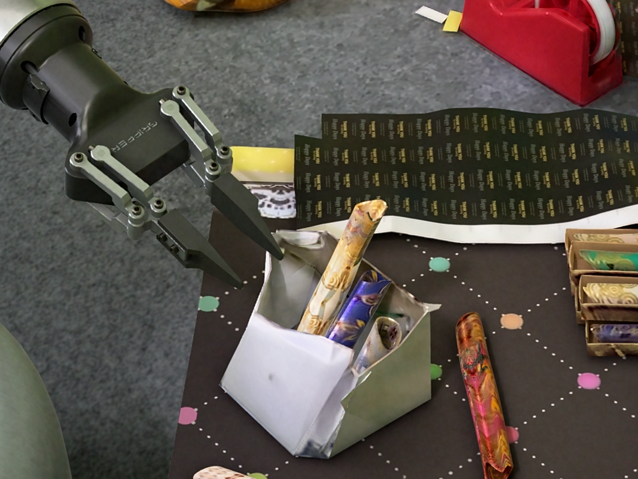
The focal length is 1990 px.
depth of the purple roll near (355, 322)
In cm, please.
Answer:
117 centimetres.
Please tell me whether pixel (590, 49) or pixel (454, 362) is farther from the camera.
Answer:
Pixel (590, 49).
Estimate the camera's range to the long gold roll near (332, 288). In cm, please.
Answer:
117 centimetres.
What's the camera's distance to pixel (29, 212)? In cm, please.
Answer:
173 centimetres.
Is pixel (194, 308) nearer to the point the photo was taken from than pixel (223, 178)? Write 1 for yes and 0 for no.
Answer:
0
